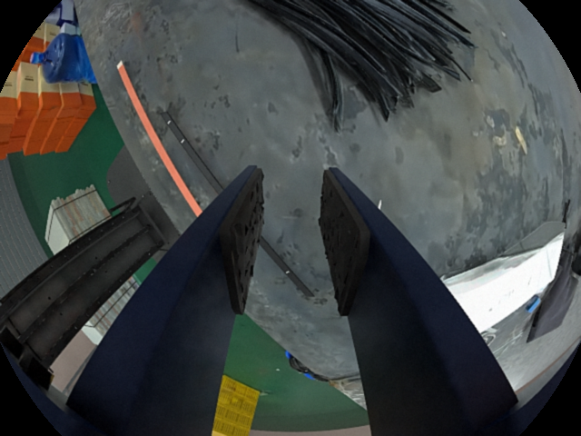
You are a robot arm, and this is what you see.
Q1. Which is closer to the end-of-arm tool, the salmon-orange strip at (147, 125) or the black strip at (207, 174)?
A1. I'd say the black strip.

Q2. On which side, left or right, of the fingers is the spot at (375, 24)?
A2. That's right.

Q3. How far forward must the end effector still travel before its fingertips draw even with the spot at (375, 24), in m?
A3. Still 0.058 m.

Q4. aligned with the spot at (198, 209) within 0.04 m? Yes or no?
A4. No.

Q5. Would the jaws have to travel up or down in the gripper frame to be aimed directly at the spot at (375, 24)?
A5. It's up.

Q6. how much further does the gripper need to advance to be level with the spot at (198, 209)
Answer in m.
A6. I'd say 0.077 m.

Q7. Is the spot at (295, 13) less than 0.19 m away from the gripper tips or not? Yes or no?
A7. Yes.

